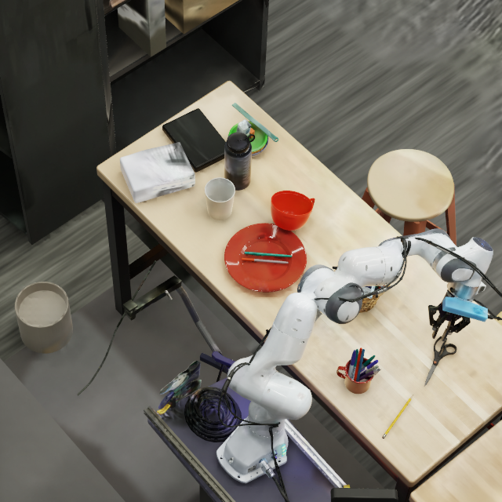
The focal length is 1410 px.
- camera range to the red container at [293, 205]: 4.63 m
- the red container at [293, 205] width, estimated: 0.13 m
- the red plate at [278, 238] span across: 0.26 m
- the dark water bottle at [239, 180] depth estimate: 4.64 m
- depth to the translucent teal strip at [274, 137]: 4.75 m
